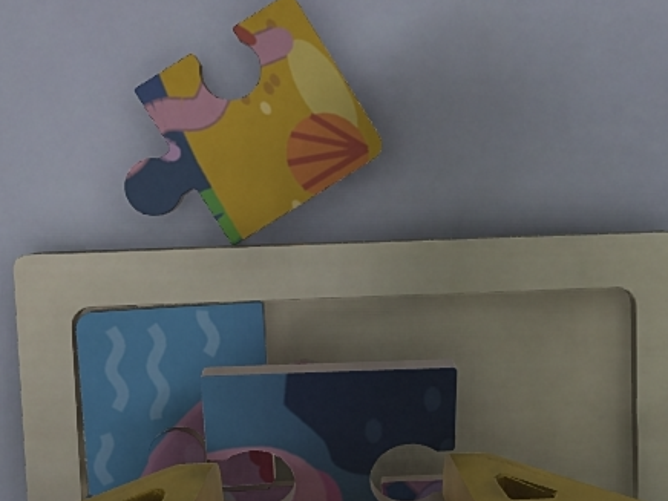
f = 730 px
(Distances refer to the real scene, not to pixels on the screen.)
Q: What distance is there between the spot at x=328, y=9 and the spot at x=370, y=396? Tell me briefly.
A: approx 6.6cm
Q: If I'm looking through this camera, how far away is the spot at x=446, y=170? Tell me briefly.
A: Looks like 12.1cm.
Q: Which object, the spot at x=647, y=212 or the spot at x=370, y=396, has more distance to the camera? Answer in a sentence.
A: The spot at x=647, y=212, it's more distant.
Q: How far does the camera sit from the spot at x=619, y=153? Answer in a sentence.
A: It's about 12.0cm away.
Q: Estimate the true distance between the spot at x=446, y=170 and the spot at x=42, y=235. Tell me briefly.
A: Roughly 6.8cm in a straight line.
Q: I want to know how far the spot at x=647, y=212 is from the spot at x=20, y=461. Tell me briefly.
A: About 11.4cm.
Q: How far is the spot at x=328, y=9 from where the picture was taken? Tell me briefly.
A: Close to 11.9cm.
